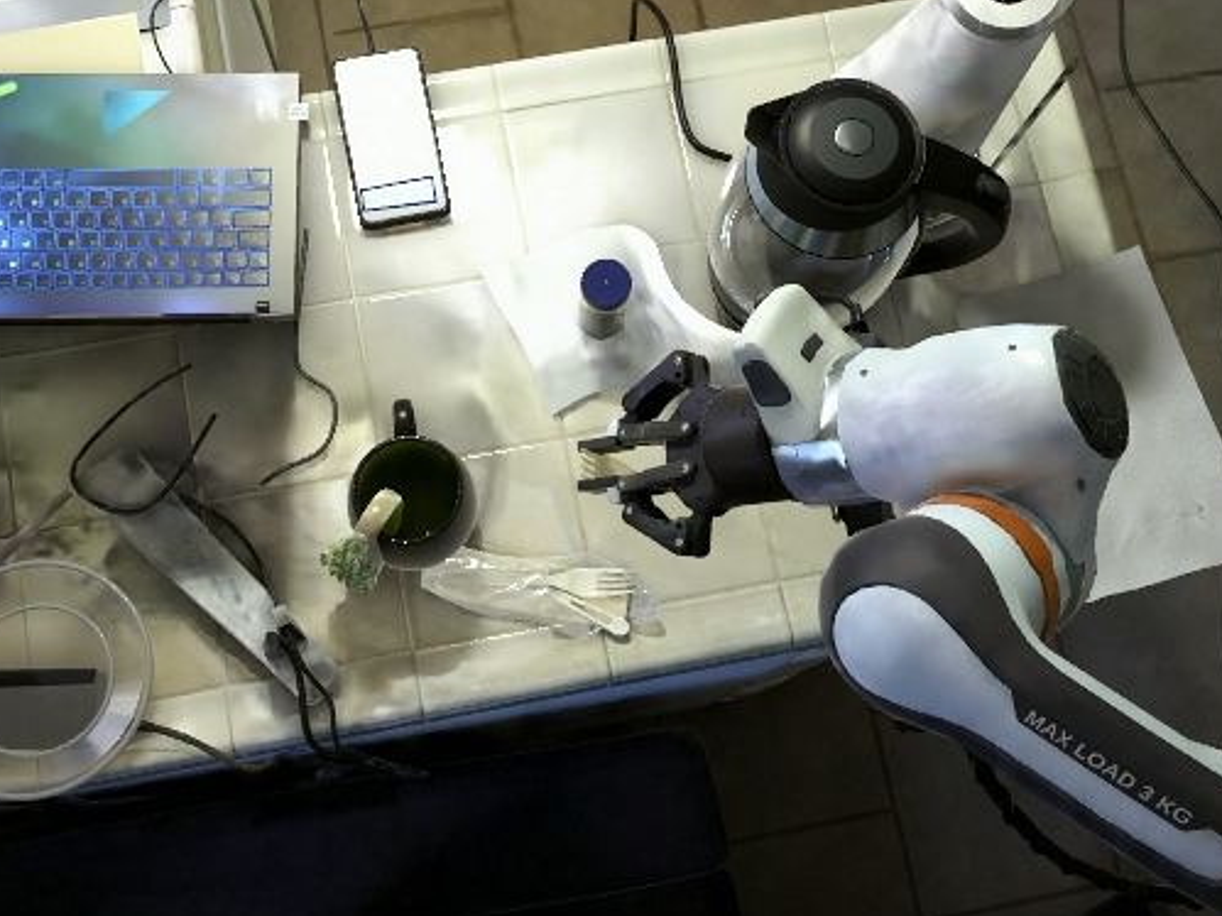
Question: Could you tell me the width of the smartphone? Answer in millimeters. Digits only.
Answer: 80

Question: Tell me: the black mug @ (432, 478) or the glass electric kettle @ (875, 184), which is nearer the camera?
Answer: glass electric kettle

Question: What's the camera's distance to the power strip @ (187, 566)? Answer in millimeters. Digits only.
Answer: 1128

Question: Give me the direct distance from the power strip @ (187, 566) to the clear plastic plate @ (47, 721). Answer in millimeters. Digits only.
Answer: 158

